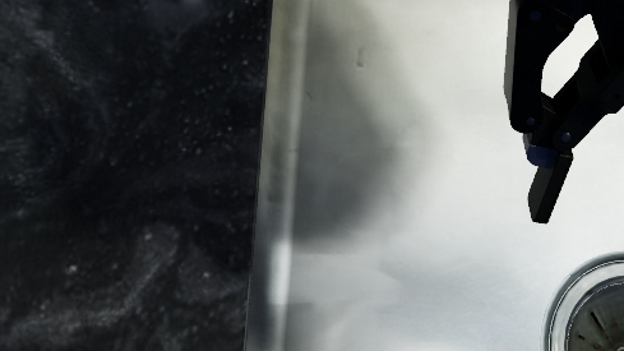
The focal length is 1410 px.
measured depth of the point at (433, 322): 0.867 meters
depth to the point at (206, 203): 0.716 meters
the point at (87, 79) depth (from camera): 0.725 meters
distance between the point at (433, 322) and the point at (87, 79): 0.273 meters
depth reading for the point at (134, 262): 0.704 meters
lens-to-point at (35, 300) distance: 0.693 meters
